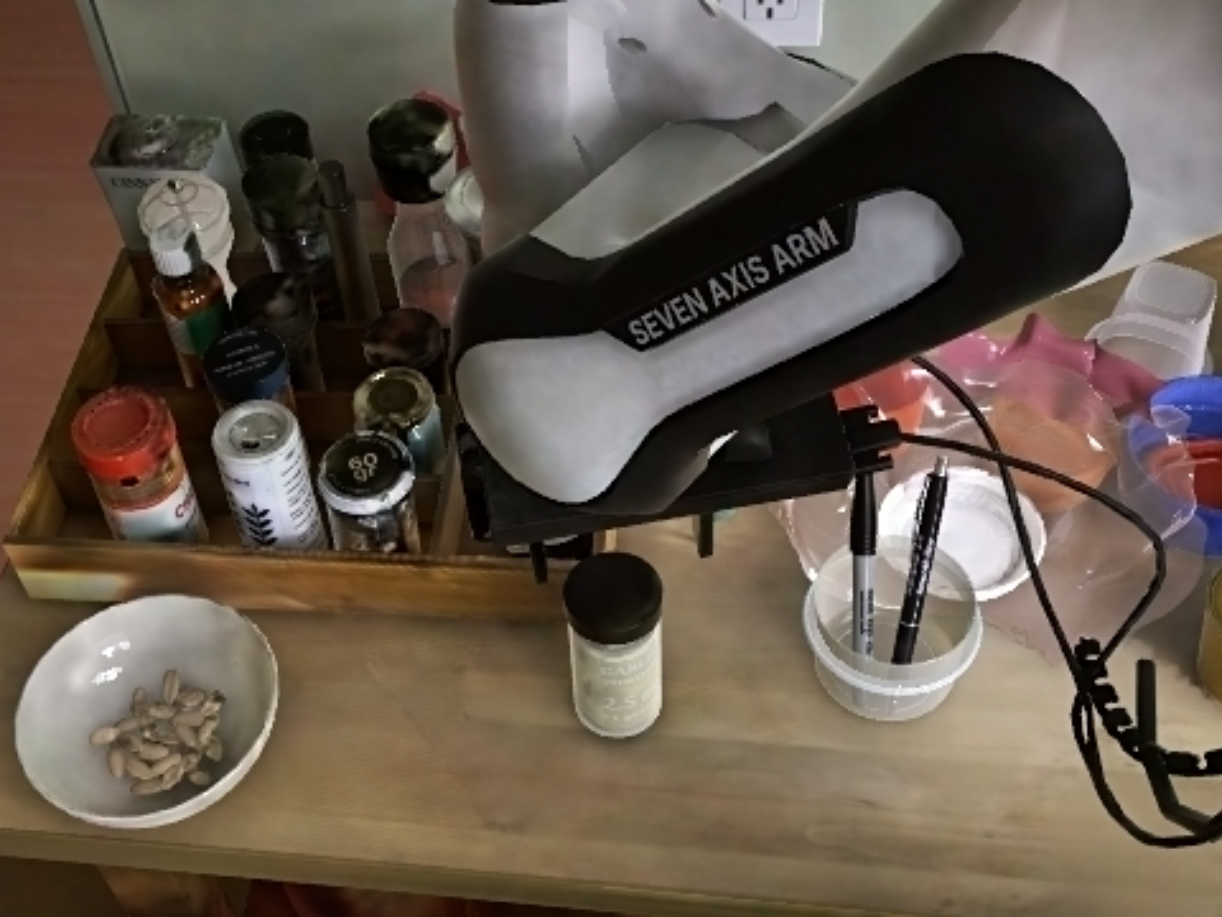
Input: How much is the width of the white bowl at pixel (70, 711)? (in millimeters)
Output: I'd say 142 mm.
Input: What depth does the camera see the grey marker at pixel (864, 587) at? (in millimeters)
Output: 881 mm.
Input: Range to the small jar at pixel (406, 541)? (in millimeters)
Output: It's 948 mm away.
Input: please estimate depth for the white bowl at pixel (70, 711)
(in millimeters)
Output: Somewhere near 917 mm.
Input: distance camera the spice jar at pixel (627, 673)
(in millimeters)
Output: About 855 mm.
